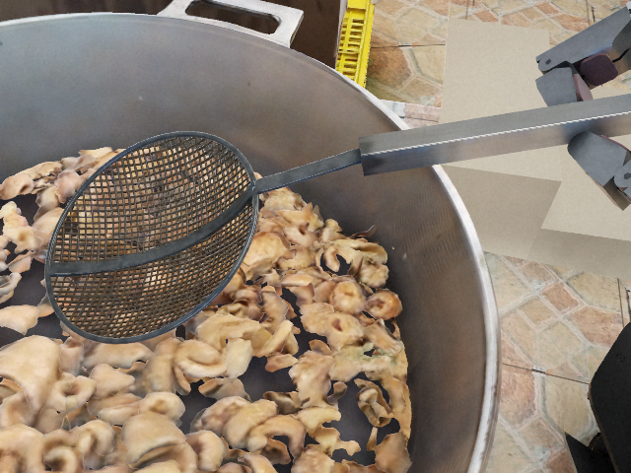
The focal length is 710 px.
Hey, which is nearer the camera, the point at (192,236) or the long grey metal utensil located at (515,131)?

Looks like the long grey metal utensil located at (515,131).

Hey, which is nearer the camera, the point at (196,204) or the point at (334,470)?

Looks like the point at (334,470).

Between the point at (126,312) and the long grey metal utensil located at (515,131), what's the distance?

Roughly 322 mm in a straight line.

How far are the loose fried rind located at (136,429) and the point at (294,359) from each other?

About 129 mm, straight-line.

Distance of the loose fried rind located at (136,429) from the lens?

493 mm or so.

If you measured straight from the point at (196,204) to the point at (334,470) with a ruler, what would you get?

I'd say 240 mm.

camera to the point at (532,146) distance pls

I'd say 515 mm.

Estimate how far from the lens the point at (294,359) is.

About 551 mm.

